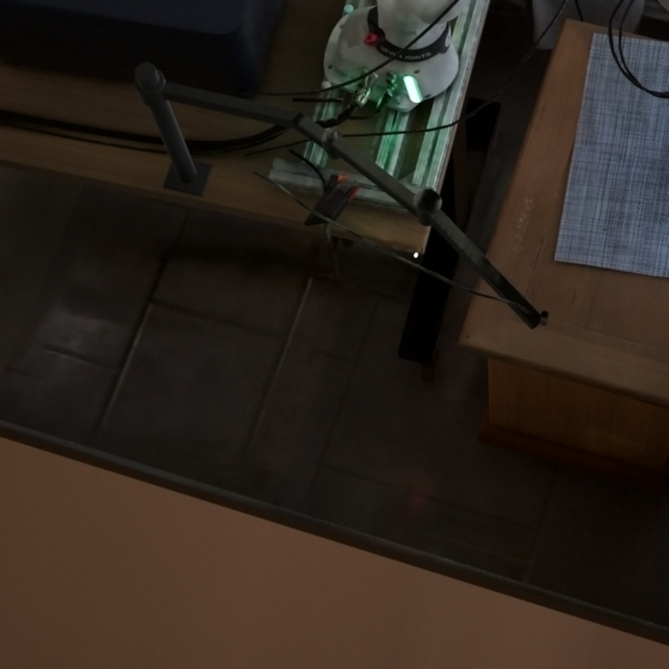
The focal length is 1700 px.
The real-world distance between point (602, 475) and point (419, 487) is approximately 37 cm.
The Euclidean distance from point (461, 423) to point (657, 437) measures 50 cm.
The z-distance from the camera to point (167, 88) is 258 cm.
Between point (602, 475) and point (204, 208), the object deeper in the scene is point (602, 475).
